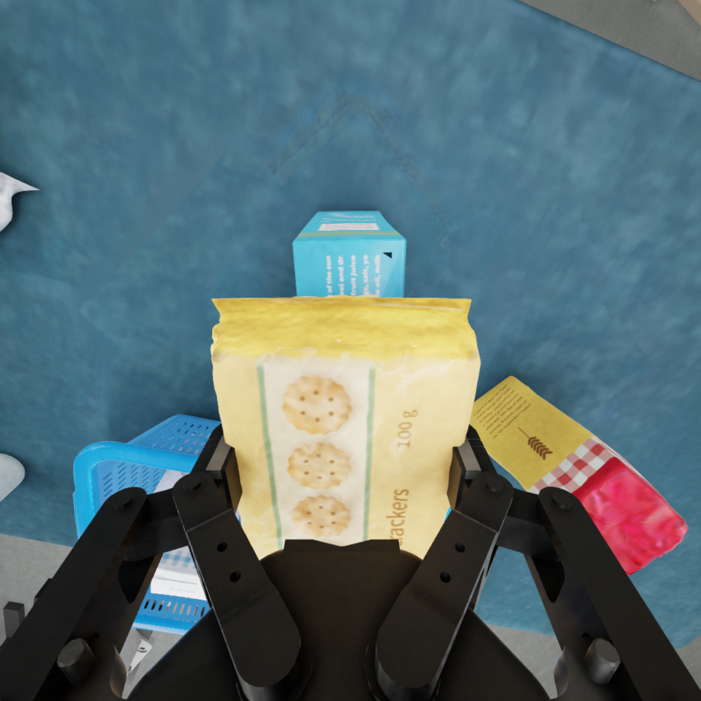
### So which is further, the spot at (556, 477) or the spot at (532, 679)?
the spot at (556, 477)

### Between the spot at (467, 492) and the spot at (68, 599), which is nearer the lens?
the spot at (68, 599)

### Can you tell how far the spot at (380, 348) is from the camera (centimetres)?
11.1 centimeters

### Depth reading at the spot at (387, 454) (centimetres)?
12.9 centimeters

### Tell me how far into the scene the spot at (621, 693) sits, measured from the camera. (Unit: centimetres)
7.2 centimeters

